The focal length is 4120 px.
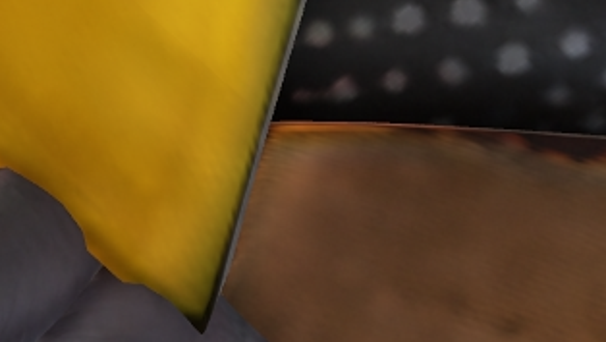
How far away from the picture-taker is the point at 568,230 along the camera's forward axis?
1.424ft

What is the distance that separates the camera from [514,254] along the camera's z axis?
0.431 m

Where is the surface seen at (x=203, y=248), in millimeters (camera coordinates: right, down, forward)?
(-10, 8, 412)

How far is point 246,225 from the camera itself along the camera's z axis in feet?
1.386

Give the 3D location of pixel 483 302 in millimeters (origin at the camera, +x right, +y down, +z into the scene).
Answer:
(19, 14, 428)

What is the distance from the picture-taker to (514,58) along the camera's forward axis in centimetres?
44.9

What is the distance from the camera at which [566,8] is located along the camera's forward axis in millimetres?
450

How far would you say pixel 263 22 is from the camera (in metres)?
0.423

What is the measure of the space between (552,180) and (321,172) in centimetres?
2.6

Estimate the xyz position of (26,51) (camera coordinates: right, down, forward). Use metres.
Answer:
(-0.028, -0.012, 0.412)

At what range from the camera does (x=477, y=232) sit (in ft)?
1.412

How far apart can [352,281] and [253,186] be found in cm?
1.4

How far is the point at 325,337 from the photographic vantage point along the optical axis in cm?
42.3

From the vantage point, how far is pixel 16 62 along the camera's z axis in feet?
1.350
